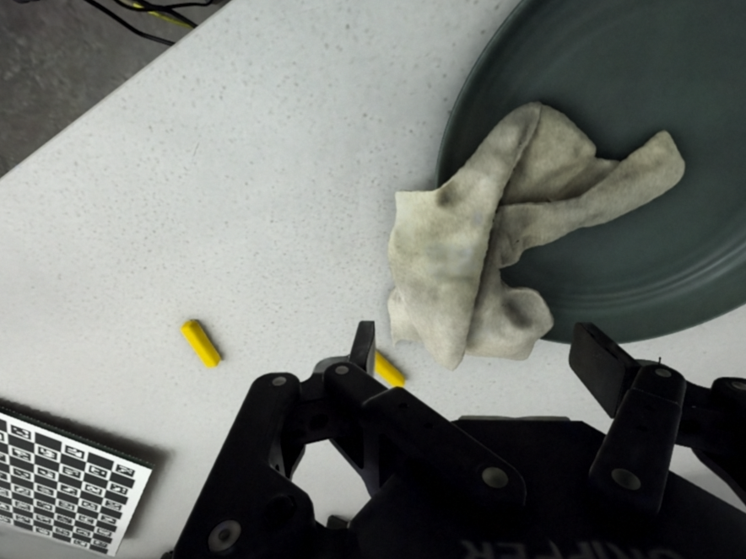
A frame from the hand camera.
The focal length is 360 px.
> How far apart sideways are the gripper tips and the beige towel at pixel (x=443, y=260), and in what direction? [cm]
left: 0.8 centimeters
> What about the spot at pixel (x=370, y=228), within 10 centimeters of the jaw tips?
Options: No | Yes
No
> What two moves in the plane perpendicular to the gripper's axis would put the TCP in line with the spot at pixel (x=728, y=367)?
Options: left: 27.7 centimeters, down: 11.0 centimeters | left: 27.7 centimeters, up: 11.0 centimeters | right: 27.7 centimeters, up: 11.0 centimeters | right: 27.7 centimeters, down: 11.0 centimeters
right: 27.7 centimeters, down: 11.0 centimeters
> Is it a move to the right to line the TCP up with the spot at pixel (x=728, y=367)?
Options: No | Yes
Yes
